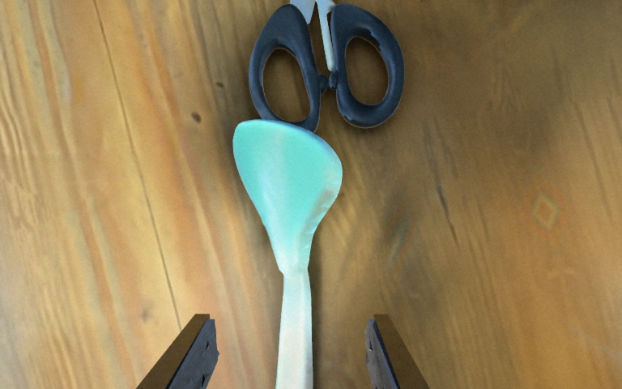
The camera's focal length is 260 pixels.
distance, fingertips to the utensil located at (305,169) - 2.3 inches
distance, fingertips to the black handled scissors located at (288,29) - 4.7 inches
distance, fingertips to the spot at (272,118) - 3.3 inches
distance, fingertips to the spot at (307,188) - 2.0 inches
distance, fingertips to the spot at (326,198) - 1.9 inches
